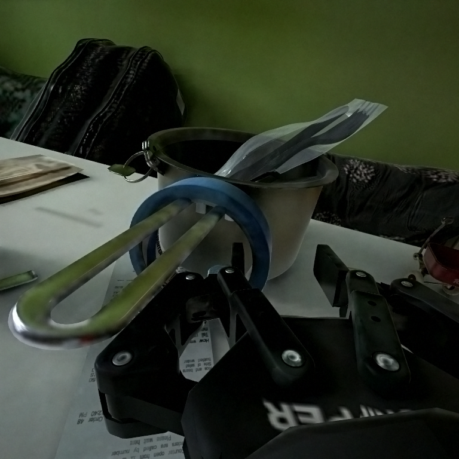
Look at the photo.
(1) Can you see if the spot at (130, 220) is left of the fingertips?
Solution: Yes
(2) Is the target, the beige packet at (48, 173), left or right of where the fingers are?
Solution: Left, that's it.
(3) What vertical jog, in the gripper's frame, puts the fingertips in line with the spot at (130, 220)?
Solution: The TCP, moving up or down in the gripper's frame to center on the spot at (130, 220), needs to go 0.7 inches down.
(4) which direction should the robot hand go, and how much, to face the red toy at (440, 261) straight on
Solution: It needs 7.5 inches right and 2.0 inches down.
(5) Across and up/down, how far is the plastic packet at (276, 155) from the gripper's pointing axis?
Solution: Move the gripper 0.4 inches right and 2.3 inches up.
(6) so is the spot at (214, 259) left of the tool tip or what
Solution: Yes
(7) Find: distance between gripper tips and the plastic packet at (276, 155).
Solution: Approximately 4.9 inches.
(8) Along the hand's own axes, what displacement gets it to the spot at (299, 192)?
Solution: The TCP reaches the spot at (299, 192) after a tool-frame translation of 0.7 inches right, 1.4 inches up and 1.4 inches forward.
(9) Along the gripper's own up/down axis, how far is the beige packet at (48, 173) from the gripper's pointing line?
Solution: Offset is 1.1 inches up.
